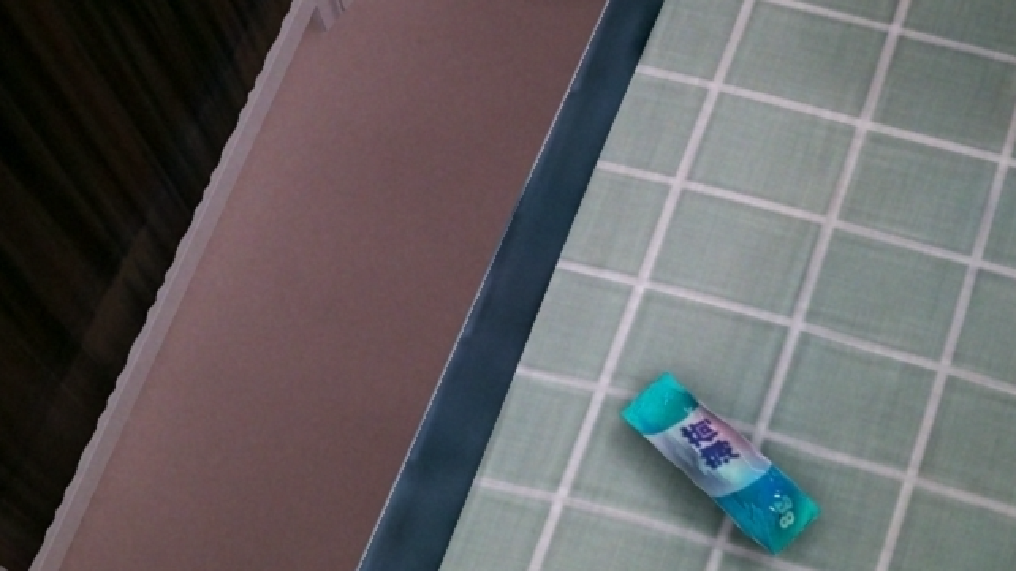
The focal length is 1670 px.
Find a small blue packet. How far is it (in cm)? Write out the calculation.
Position in the image: (695, 431)
Edges: (645, 390), (797, 534)
Span in the image = sqrt((797 - 645)^2 + (534 - 390)^2) = 209 px
True span: about 6.4 cm
Distance from the camera = focal length * true span / span in the image = 1670 * 6.4 / 209 = 51.1 cm
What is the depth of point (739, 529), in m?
0.51
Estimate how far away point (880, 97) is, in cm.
56.0
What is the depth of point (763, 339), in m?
0.53
